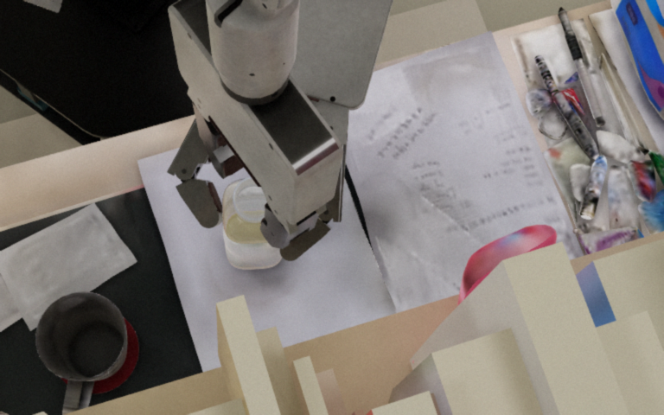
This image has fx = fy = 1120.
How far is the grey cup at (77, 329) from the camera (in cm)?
105.9
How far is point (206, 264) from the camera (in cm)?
118.5
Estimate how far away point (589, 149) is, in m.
1.234
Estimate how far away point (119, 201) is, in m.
1.201
